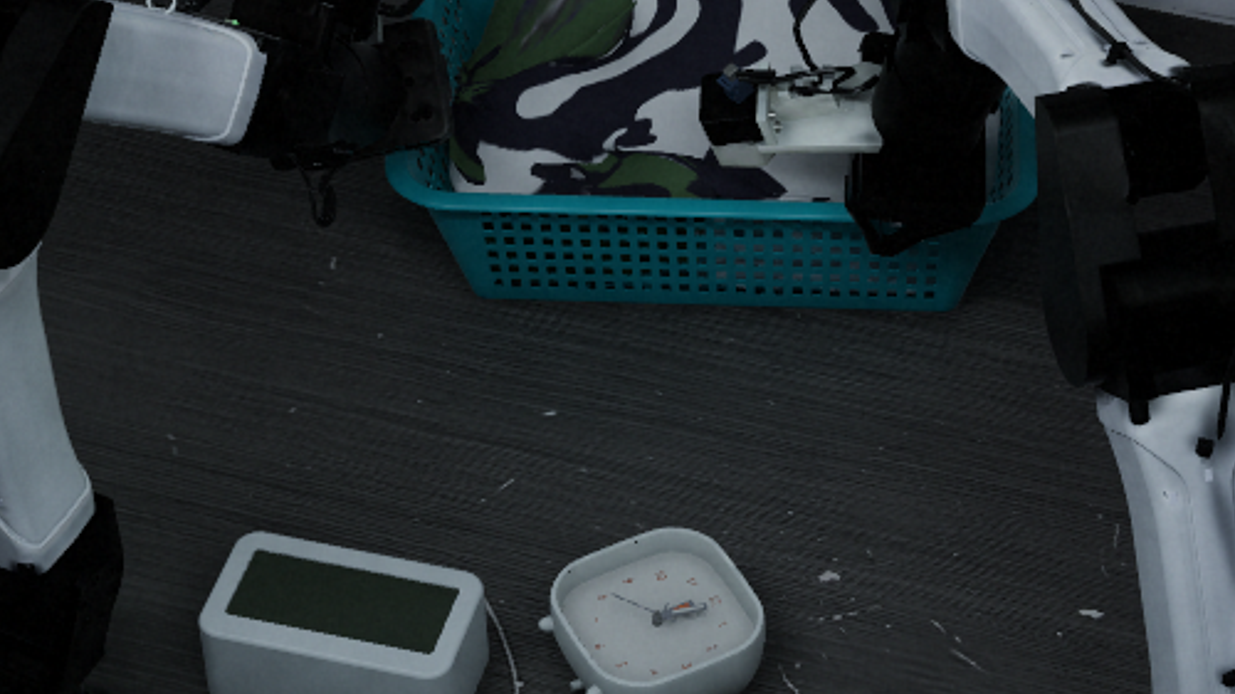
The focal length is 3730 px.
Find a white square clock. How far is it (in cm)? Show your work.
Pixel: (621, 626)
Edge pixels: (570, 665), (750, 585)
Span in the image = sqrt((750 - 570)^2 + (665 - 585)^2) = 197 px
True span ≈ 10.0 cm
Distance from the camera = focal length * true span / span in the image = 3730 * 10.0 / 197 = 189.3 cm
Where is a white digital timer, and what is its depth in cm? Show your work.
Pixel: (428, 645)
Edge pixels: (202, 610), (485, 666)
Span in the image = sqrt((485 - 202)^2 + (666 - 610)^2) = 288 px
True span ≈ 14.4 cm
Distance from the camera = focal length * true span / span in the image = 3730 * 14.4 / 288 = 186.5 cm
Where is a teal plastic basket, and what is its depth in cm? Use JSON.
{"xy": [453, 223], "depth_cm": 205.1}
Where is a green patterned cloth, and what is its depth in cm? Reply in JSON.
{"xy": [552, 1], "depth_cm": 214.7}
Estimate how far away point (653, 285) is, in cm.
209.0
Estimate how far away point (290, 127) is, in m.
1.835
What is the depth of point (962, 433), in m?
2.025
